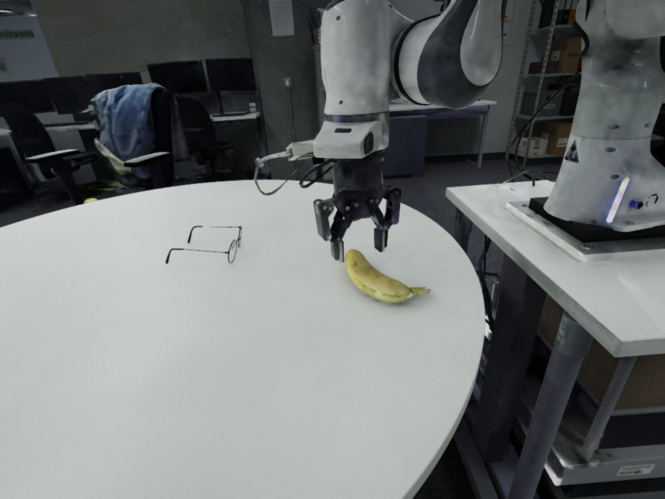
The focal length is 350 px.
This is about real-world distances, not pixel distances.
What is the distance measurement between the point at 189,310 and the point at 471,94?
0.49 meters

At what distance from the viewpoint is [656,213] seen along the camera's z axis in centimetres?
59.4

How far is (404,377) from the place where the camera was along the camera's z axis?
1.330ft

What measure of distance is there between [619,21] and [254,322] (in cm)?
68.2

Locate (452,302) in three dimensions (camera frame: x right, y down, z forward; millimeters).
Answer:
(184, 81, 531)

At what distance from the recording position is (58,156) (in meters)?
1.66

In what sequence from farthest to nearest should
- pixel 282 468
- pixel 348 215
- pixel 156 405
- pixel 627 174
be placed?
1. pixel 627 174
2. pixel 348 215
3. pixel 156 405
4. pixel 282 468

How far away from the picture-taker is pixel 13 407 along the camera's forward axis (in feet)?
1.30

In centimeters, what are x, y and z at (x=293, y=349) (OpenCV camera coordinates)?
(-5.2, 13.2, 45.6)

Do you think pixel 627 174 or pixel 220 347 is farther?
pixel 627 174

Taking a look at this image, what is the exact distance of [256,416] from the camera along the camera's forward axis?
1.209 ft

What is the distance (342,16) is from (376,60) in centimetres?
5.9

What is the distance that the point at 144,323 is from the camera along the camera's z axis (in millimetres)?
523

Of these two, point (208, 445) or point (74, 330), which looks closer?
point (208, 445)

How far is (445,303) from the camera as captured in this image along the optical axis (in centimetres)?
52.9

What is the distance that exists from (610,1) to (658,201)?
1.072 feet

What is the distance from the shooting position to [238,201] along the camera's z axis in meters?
1.02

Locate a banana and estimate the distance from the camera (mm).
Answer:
(371, 285), 535 mm
